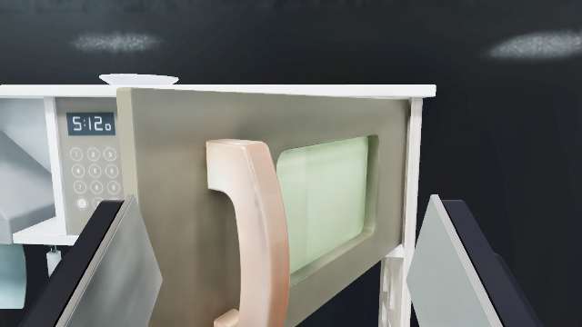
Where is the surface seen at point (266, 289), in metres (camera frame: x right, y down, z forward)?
(-0.008, 0.044, 0.128)

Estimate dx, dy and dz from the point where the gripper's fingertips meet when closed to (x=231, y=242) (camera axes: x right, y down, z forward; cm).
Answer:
(-2.3, 1.7, 5.3)

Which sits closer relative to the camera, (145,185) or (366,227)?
(145,185)

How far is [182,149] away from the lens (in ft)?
0.427

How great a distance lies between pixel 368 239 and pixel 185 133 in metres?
0.176

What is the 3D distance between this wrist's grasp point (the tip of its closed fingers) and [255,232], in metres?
0.029

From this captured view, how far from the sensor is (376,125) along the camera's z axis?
0.255m

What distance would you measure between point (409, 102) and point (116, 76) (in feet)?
0.837

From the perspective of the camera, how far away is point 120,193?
1.079 ft

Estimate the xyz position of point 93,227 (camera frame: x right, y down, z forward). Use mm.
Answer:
(-42, 14, 78)

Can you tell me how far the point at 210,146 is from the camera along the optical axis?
13.6 cm

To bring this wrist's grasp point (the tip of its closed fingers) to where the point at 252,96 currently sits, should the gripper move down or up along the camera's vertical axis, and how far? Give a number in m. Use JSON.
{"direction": "up", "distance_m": 0.045}

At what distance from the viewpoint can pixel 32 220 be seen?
365mm

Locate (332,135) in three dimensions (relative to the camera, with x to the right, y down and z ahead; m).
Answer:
(0.024, -0.016, 0.210)

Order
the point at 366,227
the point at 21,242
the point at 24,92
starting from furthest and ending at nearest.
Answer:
the point at 21,242
the point at 24,92
the point at 366,227

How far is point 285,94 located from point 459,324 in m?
0.125

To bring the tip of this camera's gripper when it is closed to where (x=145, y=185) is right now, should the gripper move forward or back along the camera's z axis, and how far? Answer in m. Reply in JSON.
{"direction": "forward", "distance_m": 0.019}

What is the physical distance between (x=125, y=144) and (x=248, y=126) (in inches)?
2.06

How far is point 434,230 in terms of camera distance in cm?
8.4

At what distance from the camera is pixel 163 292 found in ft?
0.425

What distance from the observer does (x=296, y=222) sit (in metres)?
0.207

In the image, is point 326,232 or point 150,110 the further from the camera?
point 326,232

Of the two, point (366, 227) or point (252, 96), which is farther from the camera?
point (366, 227)

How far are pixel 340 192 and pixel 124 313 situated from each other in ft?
0.582

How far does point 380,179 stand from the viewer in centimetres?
27.1

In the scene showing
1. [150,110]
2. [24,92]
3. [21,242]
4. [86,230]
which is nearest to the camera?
[86,230]
